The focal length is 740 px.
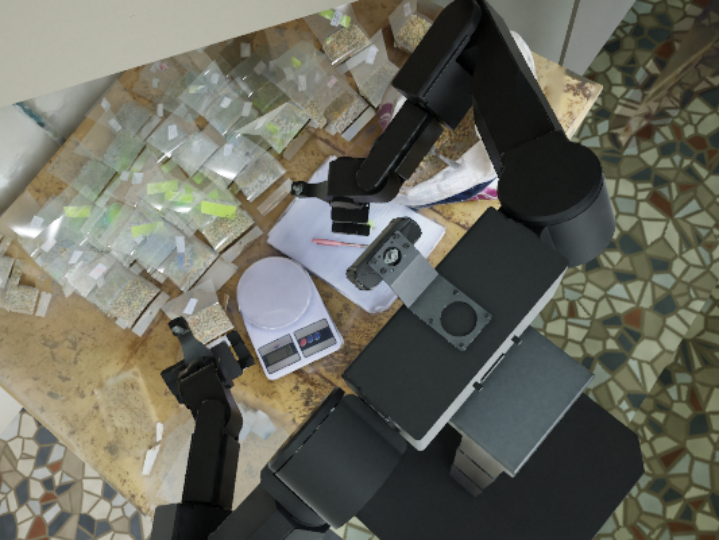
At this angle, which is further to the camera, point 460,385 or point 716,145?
point 716,145

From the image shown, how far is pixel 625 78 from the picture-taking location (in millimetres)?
2414

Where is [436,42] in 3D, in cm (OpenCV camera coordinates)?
(11.4, -33.9, 111.2)

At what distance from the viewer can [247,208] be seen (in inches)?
61.84

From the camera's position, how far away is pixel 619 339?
2.150 m

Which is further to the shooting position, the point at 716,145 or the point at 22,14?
the point at 716,145

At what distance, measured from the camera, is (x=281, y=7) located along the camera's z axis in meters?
0.740

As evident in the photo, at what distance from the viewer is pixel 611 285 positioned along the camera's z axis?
86.72 inches

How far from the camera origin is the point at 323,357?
1451 millimetres

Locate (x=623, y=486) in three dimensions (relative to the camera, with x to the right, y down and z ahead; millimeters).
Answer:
(632, 518, 1802)

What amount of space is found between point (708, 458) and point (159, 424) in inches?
57.64

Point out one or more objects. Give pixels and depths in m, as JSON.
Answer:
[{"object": "filled seed bag", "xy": [122, 293], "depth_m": 1.499}, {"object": "clear plastic seed bag", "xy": [246, 161], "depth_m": 1.554}, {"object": "white digital scale", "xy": [302, 320], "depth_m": 1.453}]

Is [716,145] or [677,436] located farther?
[716,145]

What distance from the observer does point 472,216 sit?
1513 mm

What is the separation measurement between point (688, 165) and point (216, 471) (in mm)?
1838

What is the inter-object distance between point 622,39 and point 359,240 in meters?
1.456

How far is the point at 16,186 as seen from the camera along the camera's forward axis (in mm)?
1730

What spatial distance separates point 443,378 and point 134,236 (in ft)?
3.018
